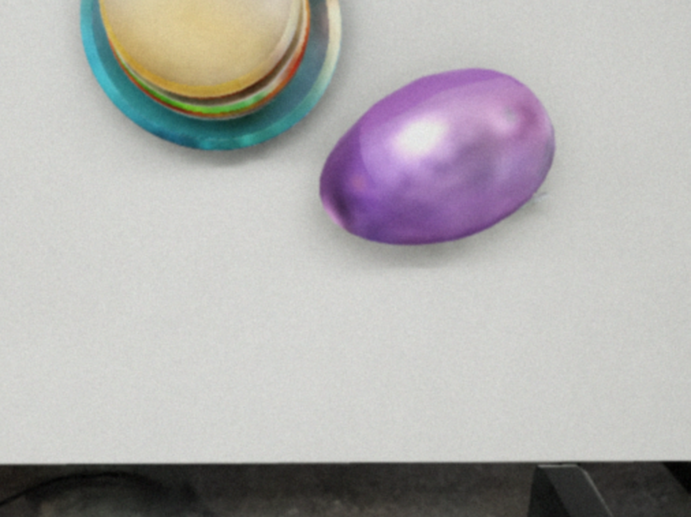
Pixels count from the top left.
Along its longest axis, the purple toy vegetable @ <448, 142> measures 82mm.
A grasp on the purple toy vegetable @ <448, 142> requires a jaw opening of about 58mm.
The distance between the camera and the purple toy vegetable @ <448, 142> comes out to 247mm.
